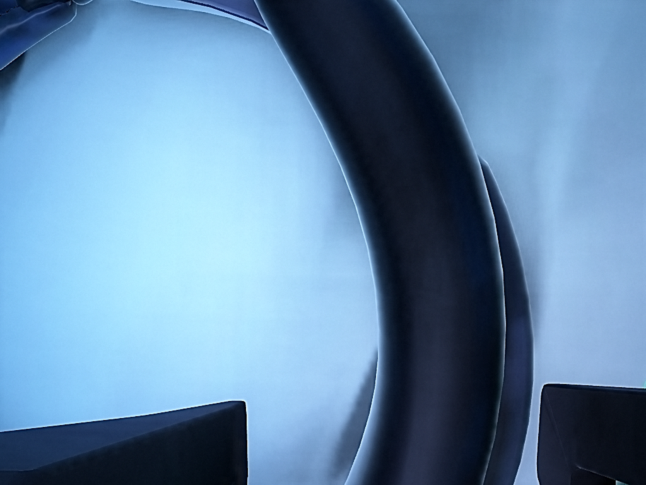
Along the viewing direction, how far away is the point at (91, 62)? 6.0 inches
How far away does the point at (597, 276) sit from the point where this was shot? 6.4 inches
From where the camera sits, does the point at (131, 396) lie nearer than the point at (482, 284)? Reply YES or NO. NO
Out of the point at (390, 457) and the point at (88, 314), which is closer in? the point at (390, 457)
Say the depth of the point at (471, 429). 4.3 inches
